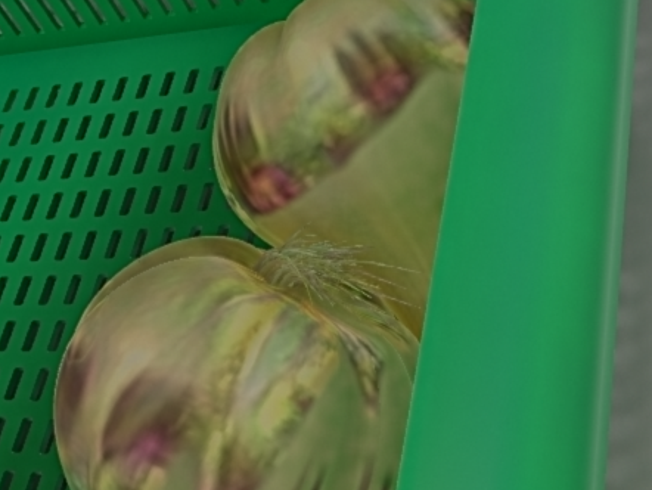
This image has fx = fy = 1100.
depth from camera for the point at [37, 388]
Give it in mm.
255 millimetres
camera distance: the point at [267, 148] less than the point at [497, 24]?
no
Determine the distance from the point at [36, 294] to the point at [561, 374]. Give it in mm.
200 millimetres
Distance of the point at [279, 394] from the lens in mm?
157 millimetres
